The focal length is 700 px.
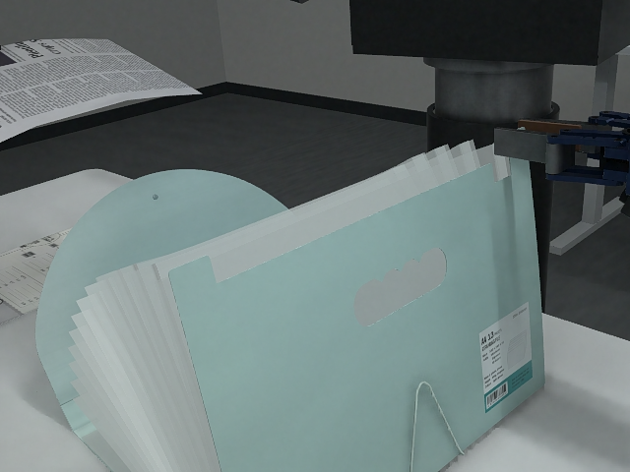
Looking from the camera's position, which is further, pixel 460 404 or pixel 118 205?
pixel 118 205

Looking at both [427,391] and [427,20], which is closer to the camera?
[427,391]

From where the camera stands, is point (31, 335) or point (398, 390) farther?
point (31, 335)

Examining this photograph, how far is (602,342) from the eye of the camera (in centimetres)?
71.0

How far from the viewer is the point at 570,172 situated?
500 millimetres

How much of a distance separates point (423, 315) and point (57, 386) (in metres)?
0.35

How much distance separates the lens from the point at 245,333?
40.4 cm

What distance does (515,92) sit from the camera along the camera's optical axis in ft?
2.57

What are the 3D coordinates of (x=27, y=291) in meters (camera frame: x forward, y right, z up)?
(0.901, -0.372, -0.072)

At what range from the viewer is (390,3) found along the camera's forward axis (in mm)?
791

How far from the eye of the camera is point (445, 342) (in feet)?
1.74

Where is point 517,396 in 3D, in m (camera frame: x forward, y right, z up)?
(0.611, 0.177, -0.141)

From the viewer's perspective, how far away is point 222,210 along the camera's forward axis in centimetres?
77.9

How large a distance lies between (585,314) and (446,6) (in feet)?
5.66

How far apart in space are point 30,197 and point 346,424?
966 millimetres

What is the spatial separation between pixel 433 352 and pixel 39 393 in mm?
409

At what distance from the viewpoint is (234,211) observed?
0.79 m
